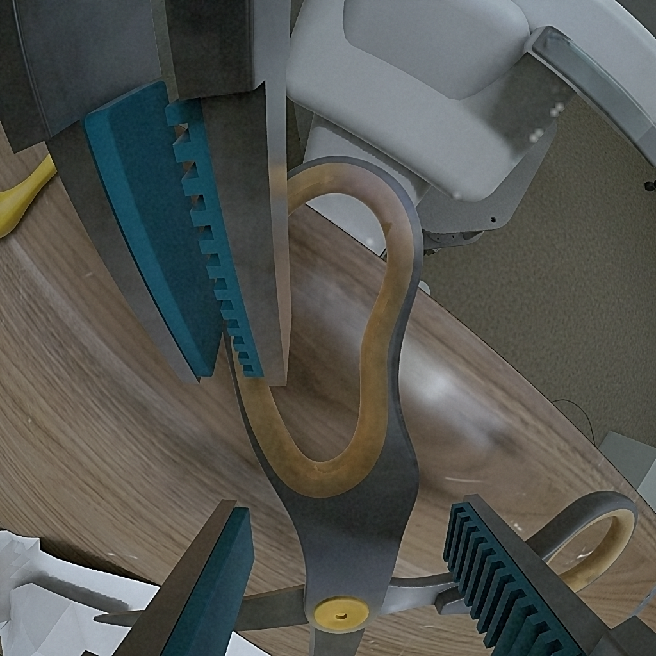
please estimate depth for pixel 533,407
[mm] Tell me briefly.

Along the camera's viewing axis, pixel 533,407 is 141 mm out.

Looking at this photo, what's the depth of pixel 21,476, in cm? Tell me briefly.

Pixel 21,476 appears at a camera distance of 14.1 cm.

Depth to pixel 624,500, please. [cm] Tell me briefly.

The camera sees pixel 624,500 at a depth of 6.8 cm.

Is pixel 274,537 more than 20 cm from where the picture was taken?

no

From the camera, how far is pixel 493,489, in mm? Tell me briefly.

Along the camera's viewing axis, pixel 493,489 is 141 mm out.

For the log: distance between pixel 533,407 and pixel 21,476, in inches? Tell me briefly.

Measured in 3D, the distance from pixel 533,407 to pixel 21,476 is 12.1 in.

